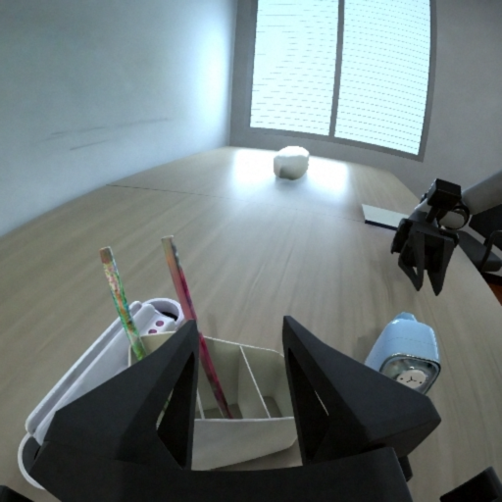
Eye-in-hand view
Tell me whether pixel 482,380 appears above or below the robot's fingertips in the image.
Below.
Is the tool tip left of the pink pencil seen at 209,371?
No.
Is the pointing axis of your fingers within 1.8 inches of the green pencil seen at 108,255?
No.
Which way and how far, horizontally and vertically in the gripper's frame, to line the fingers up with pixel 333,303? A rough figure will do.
14 centimetres right and 15 centimetres down.
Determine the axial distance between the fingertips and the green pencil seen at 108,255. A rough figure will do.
3 centimetres.
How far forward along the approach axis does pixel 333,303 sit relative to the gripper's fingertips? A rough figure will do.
21 centimetres.
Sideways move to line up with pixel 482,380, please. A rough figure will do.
32 centimetres right.
